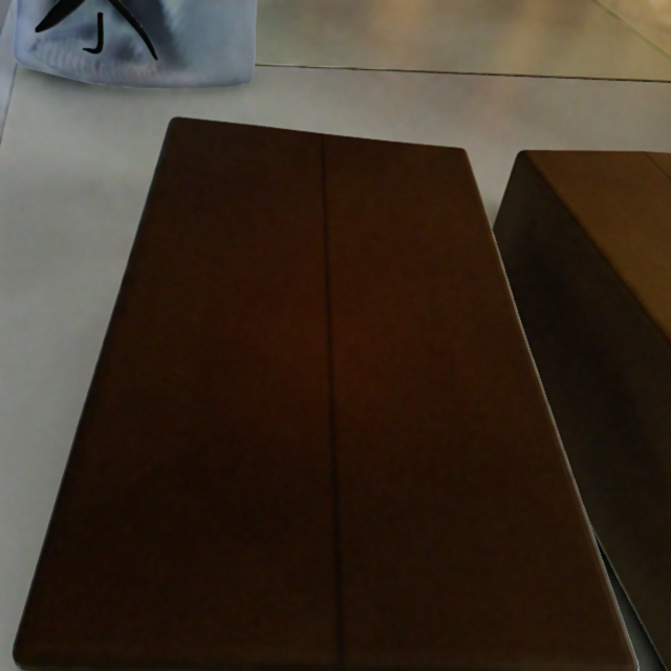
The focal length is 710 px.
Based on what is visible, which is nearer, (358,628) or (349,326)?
(358,628)

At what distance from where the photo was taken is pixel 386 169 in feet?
0.61

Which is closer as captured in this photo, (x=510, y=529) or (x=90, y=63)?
(x=510, y=529)

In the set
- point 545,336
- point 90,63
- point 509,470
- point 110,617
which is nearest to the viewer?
point 110,617

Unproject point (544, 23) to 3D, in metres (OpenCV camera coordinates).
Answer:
(0.140, -0.209, 0.473)

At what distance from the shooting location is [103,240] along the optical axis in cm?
24.0

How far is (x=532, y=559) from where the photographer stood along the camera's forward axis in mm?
107

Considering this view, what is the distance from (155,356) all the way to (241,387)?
1.7 cm

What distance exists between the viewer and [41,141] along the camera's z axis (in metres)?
0.28

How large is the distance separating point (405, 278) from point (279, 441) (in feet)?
0.17

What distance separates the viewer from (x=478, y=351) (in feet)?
0.46

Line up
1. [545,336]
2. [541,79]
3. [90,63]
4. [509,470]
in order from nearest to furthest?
1. [509,470]
2. [545,336]
3. [90,63]
4. [541,79]

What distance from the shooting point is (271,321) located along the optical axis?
138 millimetres

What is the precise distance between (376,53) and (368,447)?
0.33 m

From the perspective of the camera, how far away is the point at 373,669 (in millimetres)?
93

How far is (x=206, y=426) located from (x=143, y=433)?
1.0 cm

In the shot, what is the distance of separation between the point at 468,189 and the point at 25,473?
0.433 feet

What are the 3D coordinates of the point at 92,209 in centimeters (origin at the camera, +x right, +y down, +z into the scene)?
(-8.7, -4.5, 25.2)

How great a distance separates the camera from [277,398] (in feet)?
0.41

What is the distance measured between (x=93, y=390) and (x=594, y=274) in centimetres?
12.0

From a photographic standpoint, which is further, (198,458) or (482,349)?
(482,349)

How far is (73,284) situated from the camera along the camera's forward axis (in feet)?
0.73

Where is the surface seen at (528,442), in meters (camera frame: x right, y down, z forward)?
(0.034, 0.019, 0.124)
